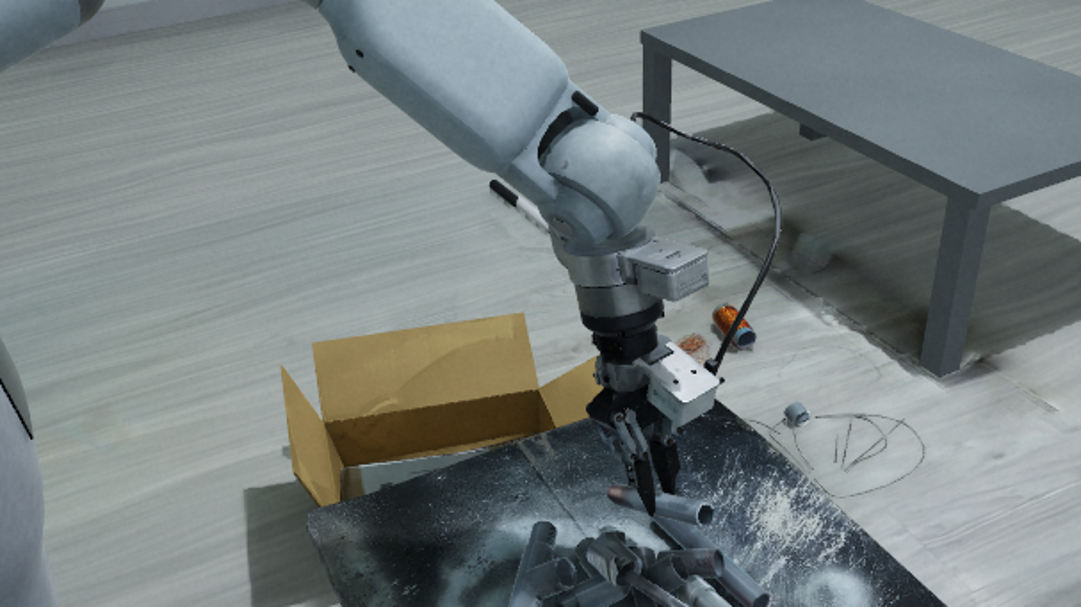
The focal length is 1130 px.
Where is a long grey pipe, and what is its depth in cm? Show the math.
Position in the image: (684, 513)
Endpoints: (655, 504), (713, 516)
Apparent span = sqrt((713 - 655)^2 + (516 - 504)^2) = 59 px
Actual span: about 5.3 cm
Depth = focal length * actual span / apparent span = 1130 * 5.3 / 59 = 101.5 cm
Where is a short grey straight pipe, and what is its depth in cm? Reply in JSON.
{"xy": [700, 566], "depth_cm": 96.9}
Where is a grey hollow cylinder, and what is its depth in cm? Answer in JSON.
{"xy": [613, 552], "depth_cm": 95.2}
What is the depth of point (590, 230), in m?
0.865
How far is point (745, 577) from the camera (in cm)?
96.9
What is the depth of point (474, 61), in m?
0.830
